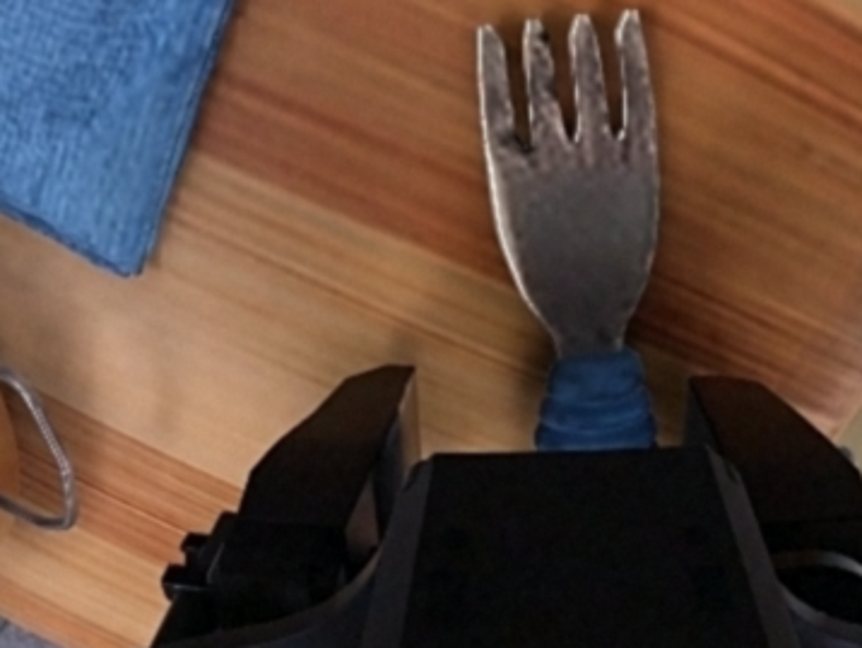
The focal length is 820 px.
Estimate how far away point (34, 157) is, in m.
0.118
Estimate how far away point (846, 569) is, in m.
0.078
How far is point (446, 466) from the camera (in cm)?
6.2
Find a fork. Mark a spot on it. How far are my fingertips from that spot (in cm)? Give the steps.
Where the fingertips would meet: at (550, 428), depth ~ 13.6 cm
Fork: at (598, 244), depth ~ 12.4 cm
Ahead = object depth - fingertip depth = 12.4 - 13.6 = -1.2 cm
Right of the fingertips ~ 0.7 cm
Down from the fingertips ~ -3.1 cm
Distance = sqrt(ahead**2 + right**2 + down**2) = sqrt((-1.2)**2 + 0.7**2 + (-3.1)**2) = 3.4 cm
